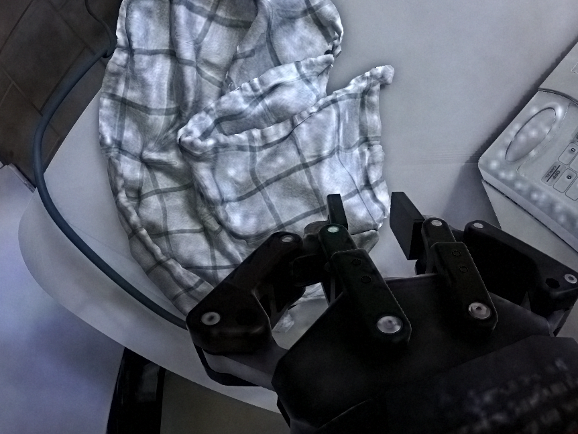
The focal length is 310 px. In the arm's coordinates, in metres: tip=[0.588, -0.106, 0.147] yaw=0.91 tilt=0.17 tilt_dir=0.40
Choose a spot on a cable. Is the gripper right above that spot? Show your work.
Cable: pixel (51, 207)
Going straight down, the gripper lands at: (336, 166)
Offset right in the picture ≈ -0.230 m
Offset up in the picture ≈ -0.002 m
Picture right, in the arm's axes = (cos(yaw), sin(yaw)) = (cos(0.91), sin(0.91)) = (0.614, 0.790)
Picture up, in the arm's axes = (-sin(yaw), cos(yaw)) = (-0.790, 0.614)
Move = offset right * picture right + offset up * picture up = -0.230 * (0.614, 0.790) + (-0.002) * (-0.790, 0.614) = (-0.140, -0.183) m
Goal = tip + move = (0.588, -0.106) + (-0.140, -0.183) = (0.448, -0.289) m
Distance to move = sqrt((-0.140)^2 + (-0.183)^2) = 0.230 m
Lined up (within 0.02 m)? 0.230 >= 0.02, so no
